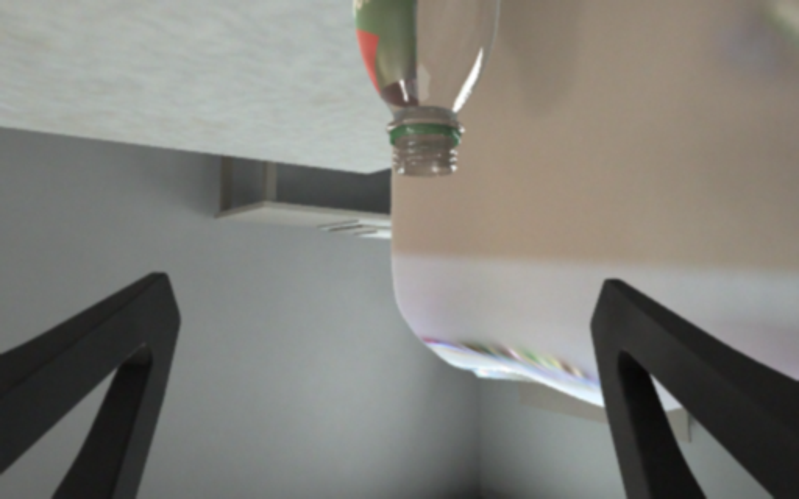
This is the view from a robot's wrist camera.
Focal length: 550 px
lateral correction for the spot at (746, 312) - Right
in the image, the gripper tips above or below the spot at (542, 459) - Above
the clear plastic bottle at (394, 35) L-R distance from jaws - Right by 0.1 cm
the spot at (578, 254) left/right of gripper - Right
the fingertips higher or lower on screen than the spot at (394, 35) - Lower
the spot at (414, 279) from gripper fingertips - 21.5 cm
